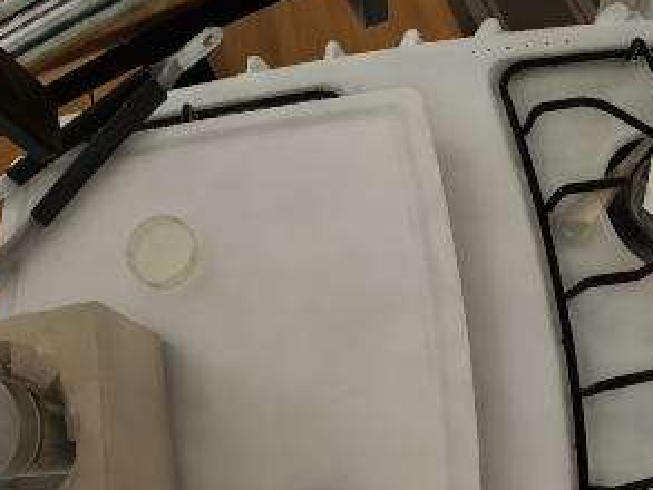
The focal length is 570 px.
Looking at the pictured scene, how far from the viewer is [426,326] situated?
28.9 cm

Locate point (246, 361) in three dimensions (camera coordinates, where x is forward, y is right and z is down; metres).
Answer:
(0.291, -0.041, 0.061)

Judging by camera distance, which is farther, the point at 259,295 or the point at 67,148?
the point at 67,148

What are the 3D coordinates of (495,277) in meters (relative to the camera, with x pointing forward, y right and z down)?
(0.336, 0.104, 0.020)

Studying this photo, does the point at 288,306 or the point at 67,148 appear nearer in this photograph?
the point at 288,306

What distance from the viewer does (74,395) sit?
0.701 ft

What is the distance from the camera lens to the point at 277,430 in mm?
276

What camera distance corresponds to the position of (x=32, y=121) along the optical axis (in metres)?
0.123

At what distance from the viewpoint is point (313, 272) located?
1.000 ft

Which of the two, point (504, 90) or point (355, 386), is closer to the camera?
point (355, 386)

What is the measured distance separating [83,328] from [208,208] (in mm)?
121

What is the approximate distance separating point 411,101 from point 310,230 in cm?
10.2

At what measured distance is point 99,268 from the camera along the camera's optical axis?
0.318m

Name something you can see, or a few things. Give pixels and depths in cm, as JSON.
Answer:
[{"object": "jar", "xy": [52, 410], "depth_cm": 21.3}]

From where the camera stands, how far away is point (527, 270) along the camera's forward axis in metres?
0.336

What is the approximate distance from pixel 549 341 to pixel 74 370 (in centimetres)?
25.9

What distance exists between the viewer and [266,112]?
34.5 centimetres

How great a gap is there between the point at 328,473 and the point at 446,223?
14.4 cm
